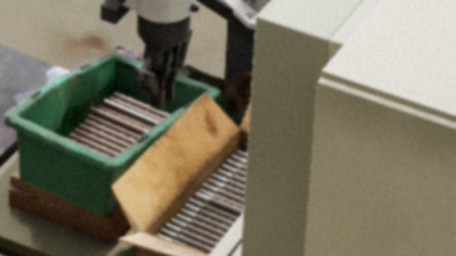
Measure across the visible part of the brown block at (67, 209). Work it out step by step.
Actual span ~ 18.2 cm
Edge pixels: (9, 189), (124, 229)
Span in pixels = sqrt((124 - 9)**2 + (229 - 189)**2) = 122 px
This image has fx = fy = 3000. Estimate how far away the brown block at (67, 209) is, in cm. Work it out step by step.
Distance = focal length * actual span / span in pixels = 3000 * 18.2 / 122 = 447.5 cm
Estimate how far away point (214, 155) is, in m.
4.372
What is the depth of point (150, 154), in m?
4.314
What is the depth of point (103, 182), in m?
4.323
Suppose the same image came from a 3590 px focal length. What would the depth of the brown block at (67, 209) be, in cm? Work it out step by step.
Distance = focal length * actual span / span in pixels = 3590 * 18.2 / 122 = 535.6 cm
